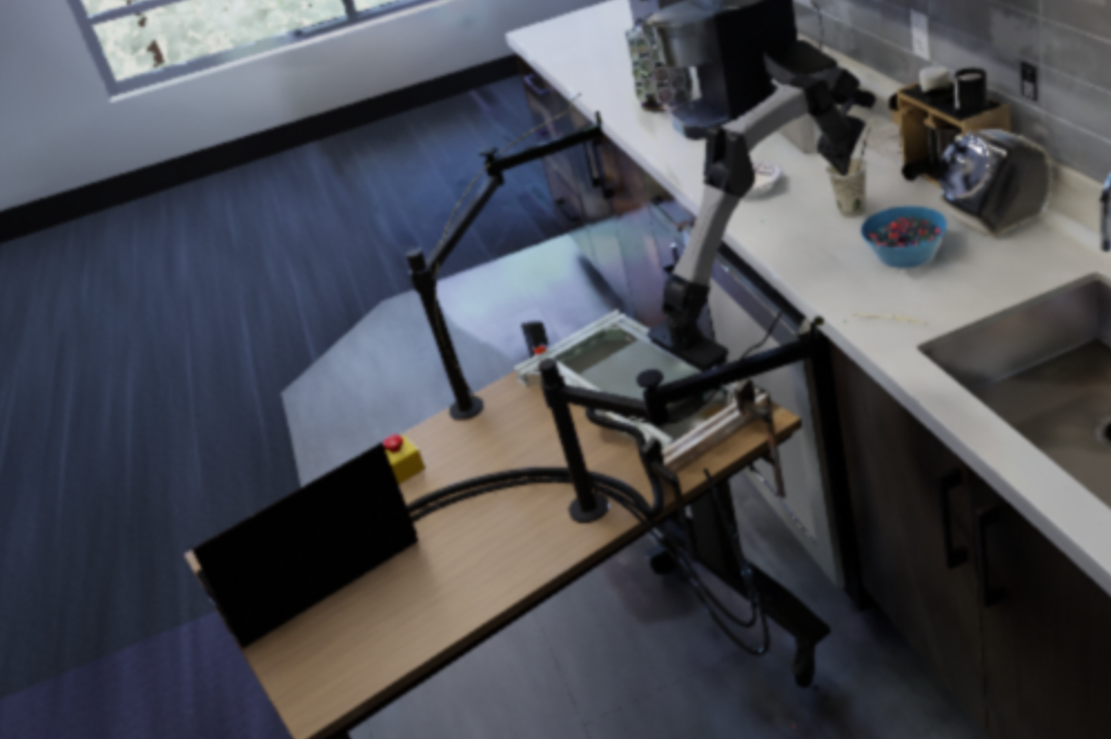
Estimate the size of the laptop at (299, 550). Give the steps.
True span ≈ 35.0 cm
Edges: (213, 600), (400, 494)
Apparent span = √((400 - 213)² + (600 - 494)²) = 215 px
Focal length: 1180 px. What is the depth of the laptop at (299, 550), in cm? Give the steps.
Depth = focal length × true span / apparent span = 1180 × 35.0 / 215 = 192.1 cm
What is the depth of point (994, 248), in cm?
240.7
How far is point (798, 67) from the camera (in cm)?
287.5
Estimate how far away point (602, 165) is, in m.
3.649
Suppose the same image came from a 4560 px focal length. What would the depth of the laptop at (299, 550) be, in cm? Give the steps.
Depth = focal length × true span / apparent span = 4560 × 35.0 / 215 = 742.3 cm
